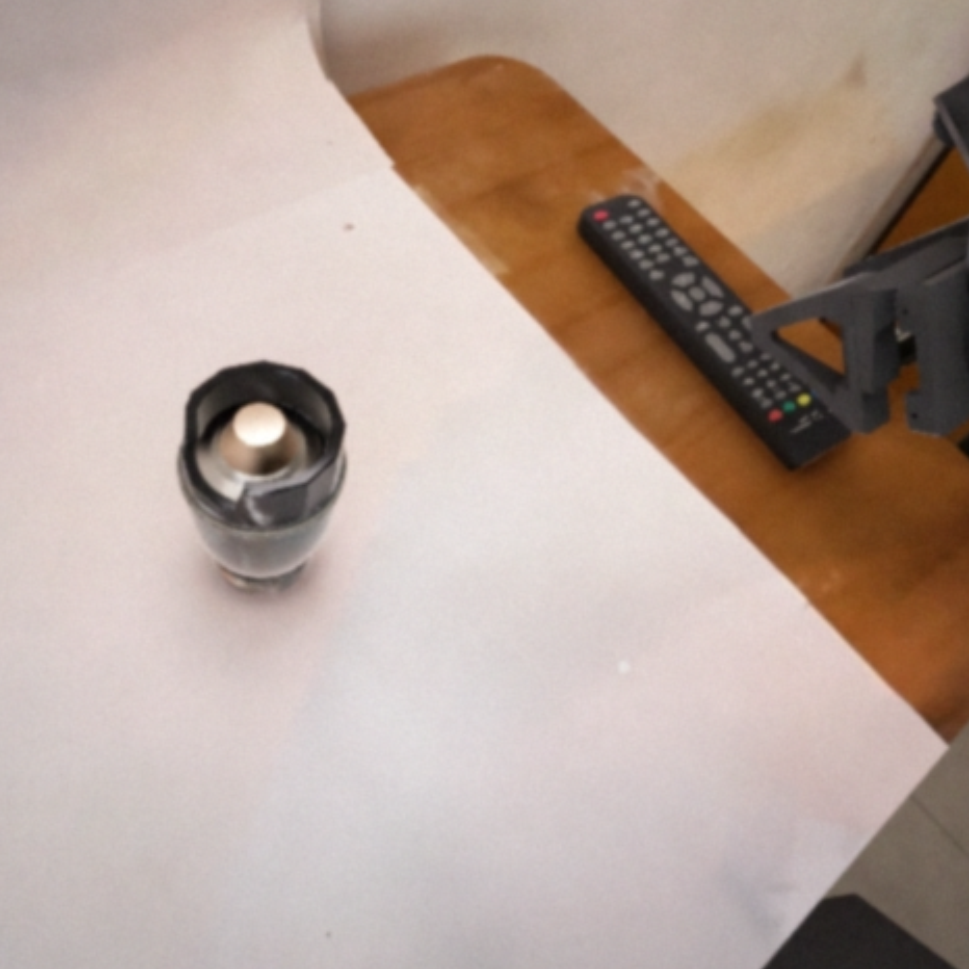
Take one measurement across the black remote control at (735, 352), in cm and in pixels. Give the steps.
Actual span ≈ 19.7 cm
Edges: (601, 201), (825, 453)
Apparent span = √((825 − 601)² + (453 − 201)²) = 337 px
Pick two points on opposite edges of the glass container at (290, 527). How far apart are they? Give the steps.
Actual span ≈ 6.0 cm
Edges: (177, 477), (344, 477)
Apparent span = 344 − 177 = 167 px
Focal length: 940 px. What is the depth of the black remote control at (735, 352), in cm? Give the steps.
Distance from the camera = focal length × actual span / apparent span = 940 × 19.7 / 337 = 54.9 cm
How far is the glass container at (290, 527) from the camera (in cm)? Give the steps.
Distance from the camera = focal length × actual span / apparent span = 940 × 6.0 / 167 = 33.8 cm
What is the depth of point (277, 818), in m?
0.354
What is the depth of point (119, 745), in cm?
35.8
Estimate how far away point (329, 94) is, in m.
0.574
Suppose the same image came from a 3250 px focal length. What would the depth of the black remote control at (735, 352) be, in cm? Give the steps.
Distance from the camera = focal length × actual span / apparent span = 3250 × 19.7 / 337 = 190.0 cm
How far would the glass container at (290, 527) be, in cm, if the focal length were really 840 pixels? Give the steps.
Distance from the camera = focal length × actual span / apparent span = 840 × 6.0 / 167 = 30.2 cm
